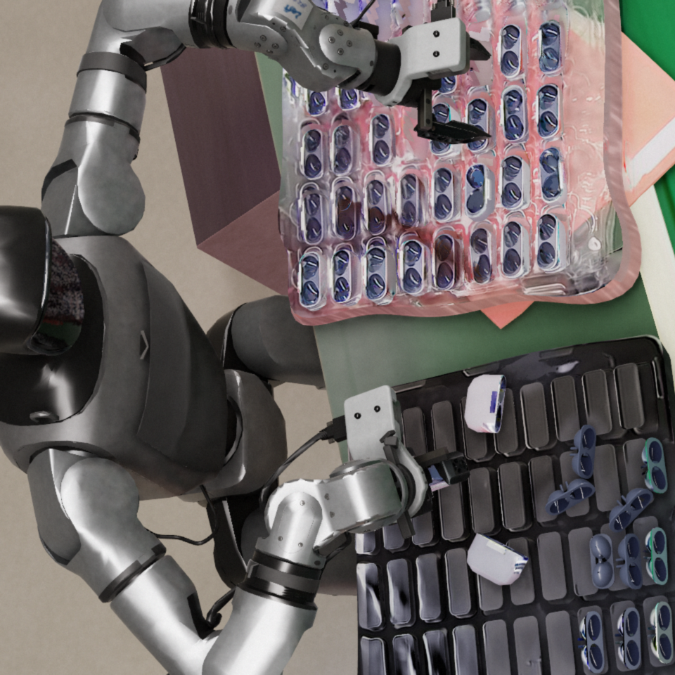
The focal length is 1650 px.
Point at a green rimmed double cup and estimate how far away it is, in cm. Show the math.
Location: (657, 572)
Opposite edges: (653, 528), (656, 583)
Span in the image = sqrt((656 - 653)**2 + (583 - 528)**2) = 55 px
Physical span ~ 4.9 cm
Distance from the camera = focal length * physical span / span in the image = 1650 * 4.9 / 55 = 147.0 cm
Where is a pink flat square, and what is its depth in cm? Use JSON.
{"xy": [665, 140], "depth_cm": 163.5}
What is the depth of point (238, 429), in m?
1.722
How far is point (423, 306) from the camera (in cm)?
165.4
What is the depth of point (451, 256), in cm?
164.1
